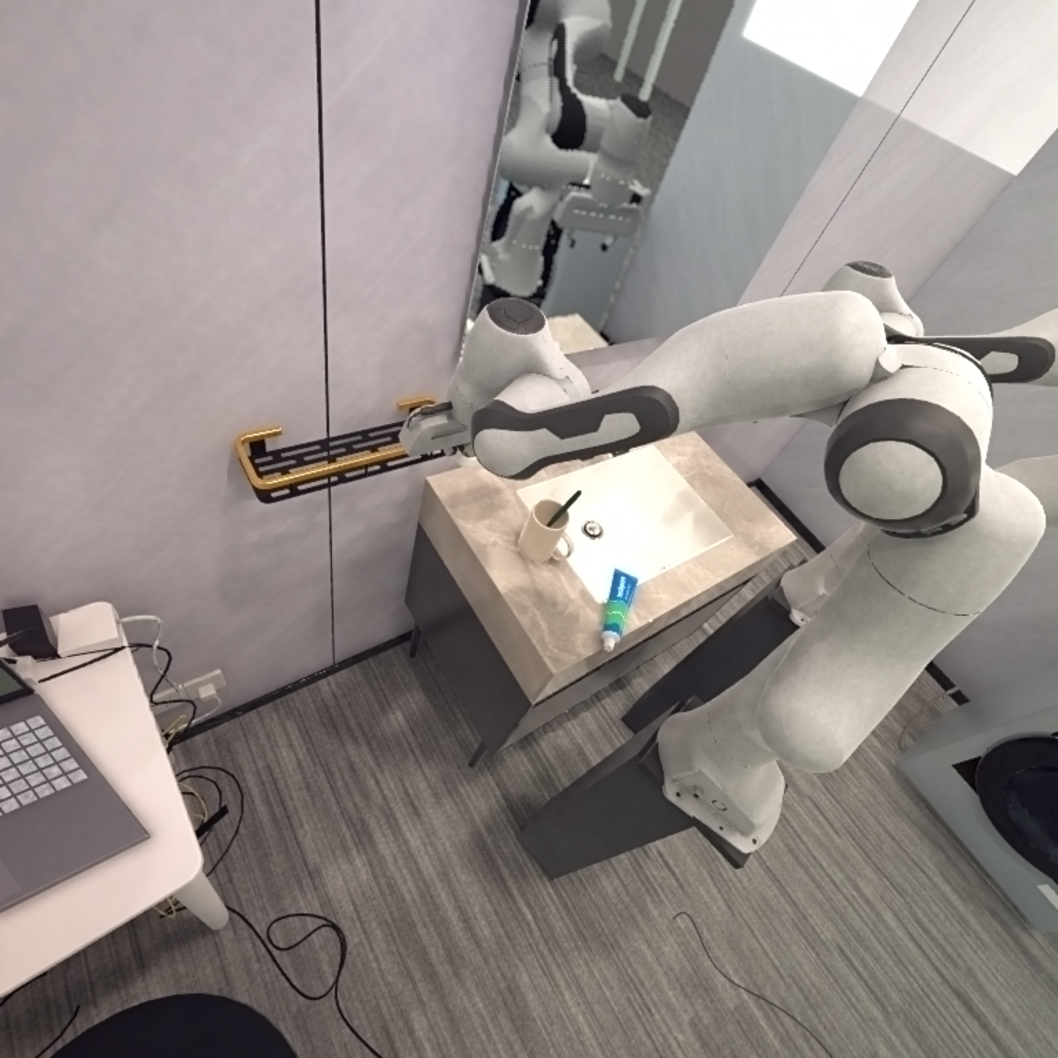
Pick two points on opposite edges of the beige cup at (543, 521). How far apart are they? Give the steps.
True span ≈ 12.5 cm
Endpoints: (542, 500), (547, 560)
Apparent span = √((547 − 542)² + (560 − 500)²) = 60 px
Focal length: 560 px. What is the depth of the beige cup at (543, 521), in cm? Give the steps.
Distance = focal length × true span / apparent span = 560 × 12.5 / 60 = 116.7 cm
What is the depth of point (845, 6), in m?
0.834
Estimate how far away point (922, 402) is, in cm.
41.4
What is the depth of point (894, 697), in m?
0.576
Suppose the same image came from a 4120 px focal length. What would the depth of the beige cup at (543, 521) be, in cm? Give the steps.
Distance = focal length × true span / apparent span = 4120 × 12.5 / 60 = 858.3 cm
